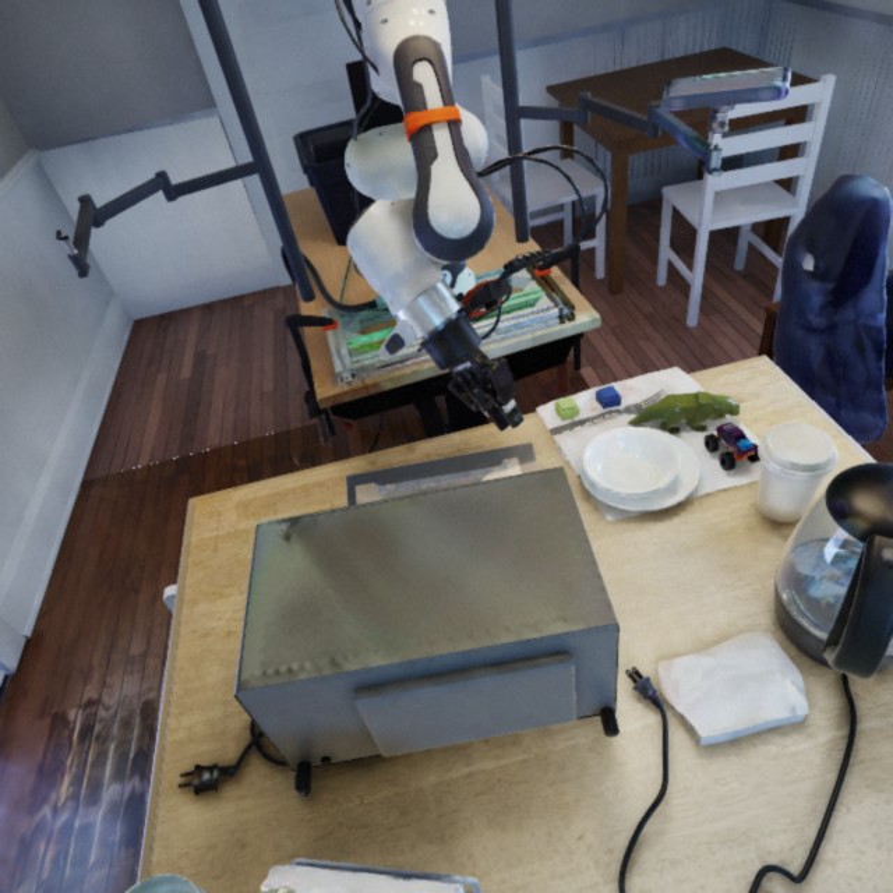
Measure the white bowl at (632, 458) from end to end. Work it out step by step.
Real size: about 13.5 cm
Endpoints: (583, 460), (680, 460)
Size in pixels = 680 - 583 = 97 px
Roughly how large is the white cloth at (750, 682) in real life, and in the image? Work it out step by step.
Real size: about 14.5 cm
Endpoints: (669, 704), (798, 670)
Size in pixels = sqrt((798 - 669)^2 + (704 - 670)^2) = 133 px
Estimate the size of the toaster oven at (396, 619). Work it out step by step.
Real size: about 35.0 cm
Endpoints: (240, 648), (603, 583)
Size in pixels = sqrt((603 - 240)^2 + (648 - 583)^2) = 369 px
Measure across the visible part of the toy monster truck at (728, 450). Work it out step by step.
Real size: about 5.0 cm
Endpoints: (718, 459), (746, 436)
Size in pixels = sqrt((746 - 718)^2 + (459 - 436)^2) = 36 px
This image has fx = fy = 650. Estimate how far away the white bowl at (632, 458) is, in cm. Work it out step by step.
Distance = focal length * real size / size in pixels = 650 * 13.5 / 97 = 90.5 cm
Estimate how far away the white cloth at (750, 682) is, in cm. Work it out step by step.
Distance = focal length * real size / size in pixels = 650 * 14.5 / 133 = 70.9 cm
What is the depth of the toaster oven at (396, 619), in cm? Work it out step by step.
Distance = focal length * real size / size in pixels = 650 * 35.0 / 369 = 61.7 cm
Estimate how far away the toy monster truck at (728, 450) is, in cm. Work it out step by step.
Distance = focal length * real size / size in pixels = 650 * 5.0 / 36 = 90.3 cm
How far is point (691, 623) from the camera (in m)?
0.792
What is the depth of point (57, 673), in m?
1.967
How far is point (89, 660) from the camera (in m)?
1.983
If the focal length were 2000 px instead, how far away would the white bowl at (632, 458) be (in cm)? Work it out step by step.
Distance = focal length * real size / size in pixels = 2000 * 13.5 / 97 = 278.4 cm
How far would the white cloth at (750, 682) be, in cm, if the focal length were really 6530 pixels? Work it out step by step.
Distance = focal length * real size / size in pixels = 6530 * 14.5 / 133 = 711.9 cm
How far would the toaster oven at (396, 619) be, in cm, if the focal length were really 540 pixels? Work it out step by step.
Distance = focal length * real size / size in pixels = 540 * 35.0 / 369 = 51.2 cm
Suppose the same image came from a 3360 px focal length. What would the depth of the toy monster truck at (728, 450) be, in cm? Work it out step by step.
Distance = focal length * real size / size in pixels = 3360 * 5.0 / 36 = 466.7 cm
